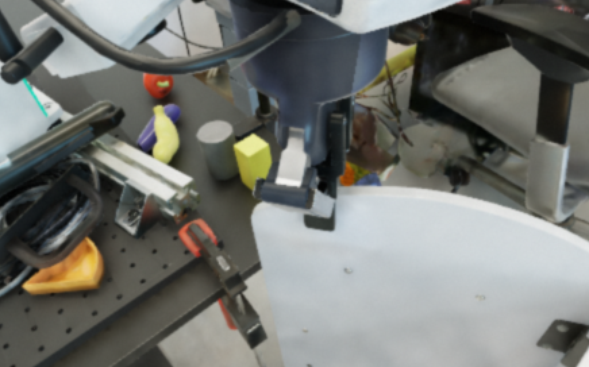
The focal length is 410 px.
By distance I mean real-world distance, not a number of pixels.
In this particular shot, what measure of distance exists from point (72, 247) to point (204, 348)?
78.3 cm

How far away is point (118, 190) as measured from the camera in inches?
19.86

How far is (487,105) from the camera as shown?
2.983ft

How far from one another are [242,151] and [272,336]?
2.593ft

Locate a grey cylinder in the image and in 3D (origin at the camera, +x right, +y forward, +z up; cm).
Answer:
(214, 142), at (-9.4, 47.6, 4.8)

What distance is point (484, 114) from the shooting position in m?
0.903

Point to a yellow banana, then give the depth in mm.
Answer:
(165, 124), 554 mm

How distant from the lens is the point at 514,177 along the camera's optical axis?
144.9 centimetres

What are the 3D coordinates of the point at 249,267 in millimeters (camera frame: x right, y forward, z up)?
(-47, 426, -87)

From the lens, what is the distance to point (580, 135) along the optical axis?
2.743 feet

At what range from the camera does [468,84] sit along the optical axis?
964 millimetres

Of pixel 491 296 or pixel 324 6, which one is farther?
pixel 491 296

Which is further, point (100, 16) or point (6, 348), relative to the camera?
point (6, 348)

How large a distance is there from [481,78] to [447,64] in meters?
0.545

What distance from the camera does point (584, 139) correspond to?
82.8 cm

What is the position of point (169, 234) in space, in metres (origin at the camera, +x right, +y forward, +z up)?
(-0.137, 0.449, -0.055)

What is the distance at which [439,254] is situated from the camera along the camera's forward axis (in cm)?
29.3

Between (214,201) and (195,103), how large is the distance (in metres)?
0.225

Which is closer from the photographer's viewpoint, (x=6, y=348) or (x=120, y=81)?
(x=6, y=348)
